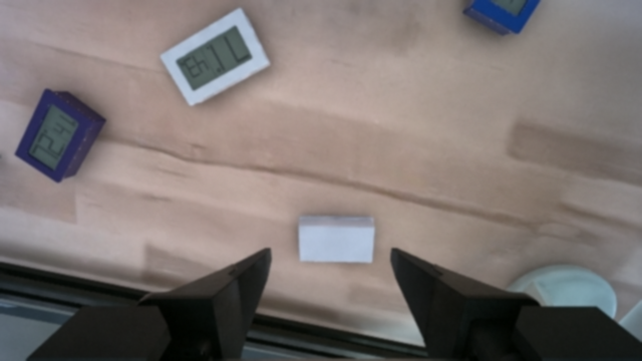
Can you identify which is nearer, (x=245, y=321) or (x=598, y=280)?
(x=245, y=321)

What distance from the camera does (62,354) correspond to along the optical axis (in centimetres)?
7.4

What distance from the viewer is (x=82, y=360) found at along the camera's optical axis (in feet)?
0.237

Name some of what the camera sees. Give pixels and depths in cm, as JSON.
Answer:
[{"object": "purple digital timer", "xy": [50, 130], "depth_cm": 17.6}, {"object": "white box", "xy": [318, 236], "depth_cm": 19.3}]

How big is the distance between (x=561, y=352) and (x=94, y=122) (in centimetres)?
25.8

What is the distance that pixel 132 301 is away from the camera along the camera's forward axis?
220 millimetres

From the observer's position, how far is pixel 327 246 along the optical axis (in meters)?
0.196

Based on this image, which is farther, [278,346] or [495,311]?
[278,346]

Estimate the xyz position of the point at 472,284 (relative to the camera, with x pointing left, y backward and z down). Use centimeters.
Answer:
(-6.1, -10.6, 4.2)

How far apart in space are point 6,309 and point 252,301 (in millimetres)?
1891

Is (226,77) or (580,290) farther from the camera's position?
(580,290)

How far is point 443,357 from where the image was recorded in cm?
10.9

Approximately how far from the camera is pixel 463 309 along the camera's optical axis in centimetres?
9.5

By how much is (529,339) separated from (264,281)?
0.393 feet

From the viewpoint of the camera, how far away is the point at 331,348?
22.3 centimetres

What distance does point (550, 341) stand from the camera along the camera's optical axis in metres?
0.077

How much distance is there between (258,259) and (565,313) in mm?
127

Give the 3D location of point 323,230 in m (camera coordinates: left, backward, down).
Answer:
(-0.002, -0.191, 0.036)
